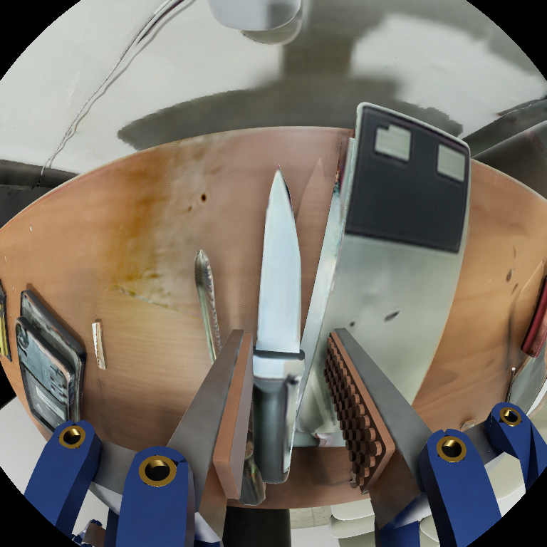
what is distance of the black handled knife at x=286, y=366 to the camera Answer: 79 mm.
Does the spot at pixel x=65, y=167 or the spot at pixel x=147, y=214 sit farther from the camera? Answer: The spot at pixel x=65, y=167.
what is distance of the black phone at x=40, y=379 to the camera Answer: 88 mm.
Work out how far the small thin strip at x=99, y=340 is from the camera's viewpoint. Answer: 93 mm.
